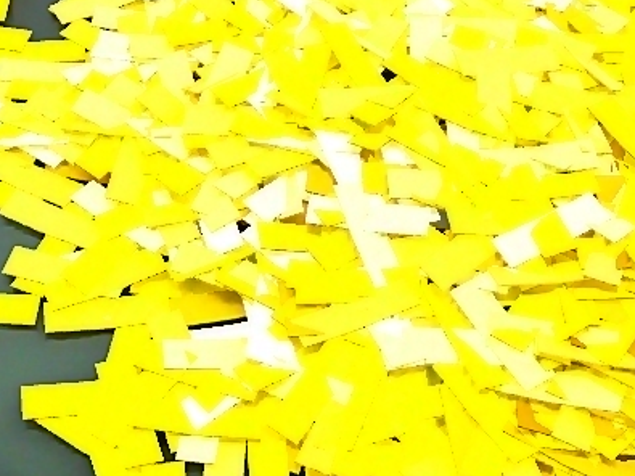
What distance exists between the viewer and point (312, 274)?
158mm

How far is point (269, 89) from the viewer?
0.574 ft

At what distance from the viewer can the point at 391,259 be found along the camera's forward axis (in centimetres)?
16.0

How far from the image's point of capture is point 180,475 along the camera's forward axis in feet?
0.476

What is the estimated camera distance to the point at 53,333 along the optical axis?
0.158 meters

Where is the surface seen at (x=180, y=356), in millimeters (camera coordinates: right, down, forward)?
(-15, 13, 153)

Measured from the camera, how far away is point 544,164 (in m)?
0.167

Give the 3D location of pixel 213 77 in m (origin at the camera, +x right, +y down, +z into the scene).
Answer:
(-0.013, -0.020, 0.177)

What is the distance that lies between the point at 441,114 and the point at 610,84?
0.077 ft

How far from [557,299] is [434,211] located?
18mm

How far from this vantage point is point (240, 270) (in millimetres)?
160

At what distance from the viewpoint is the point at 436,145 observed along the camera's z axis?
0.167 m

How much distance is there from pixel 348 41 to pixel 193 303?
42 millimetres

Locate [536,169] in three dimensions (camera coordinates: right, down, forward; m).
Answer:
(0.026, -0.008, 0.167)

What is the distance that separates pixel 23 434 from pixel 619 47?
0.090 metres

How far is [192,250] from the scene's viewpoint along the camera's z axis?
0.528ft
